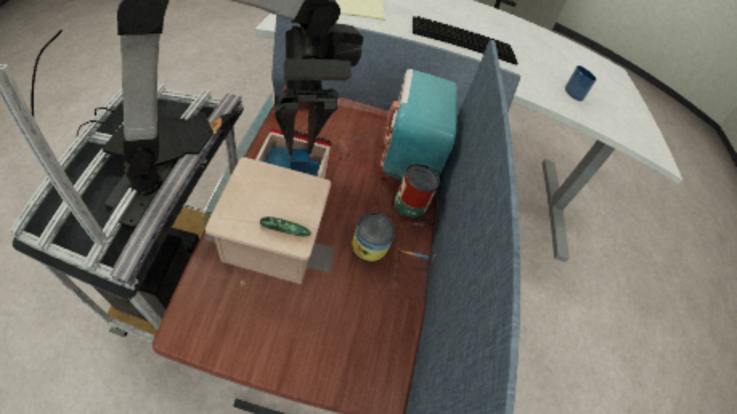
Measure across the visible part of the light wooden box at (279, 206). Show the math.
Actual span ~ 17.2 cm
Endpoints: (261, 272), (290, 168)
Apparent span = sqrt((290 - 261)**2 + (272 - 168)**2) = 108 px
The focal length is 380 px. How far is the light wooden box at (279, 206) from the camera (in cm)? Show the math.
Depth = focal length * actual span / apparent span = 380 * 17.2 / 108 = 60.5 cm
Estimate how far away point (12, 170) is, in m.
1.505
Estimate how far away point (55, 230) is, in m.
0.614
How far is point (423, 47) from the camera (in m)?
0.800
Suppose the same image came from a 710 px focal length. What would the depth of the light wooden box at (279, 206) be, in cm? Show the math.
Depth = focal length * actual span / apparent span = 710 * 17.2 / 108 = 113.1 cm
